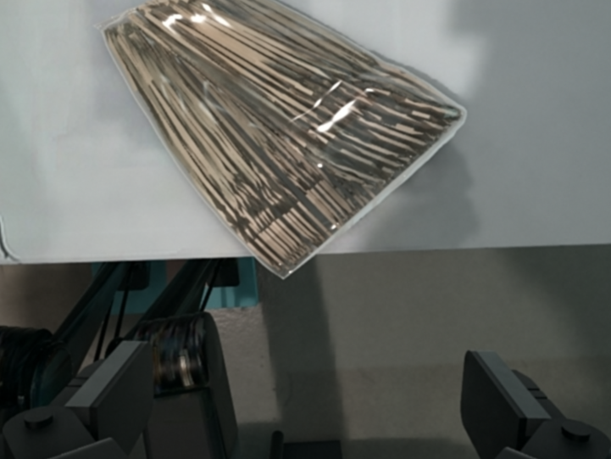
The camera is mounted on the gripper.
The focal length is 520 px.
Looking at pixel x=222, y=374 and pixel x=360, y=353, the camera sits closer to pixel x=222, y=374.
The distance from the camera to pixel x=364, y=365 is 1142 mm.
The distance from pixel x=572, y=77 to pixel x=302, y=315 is 847 mm.
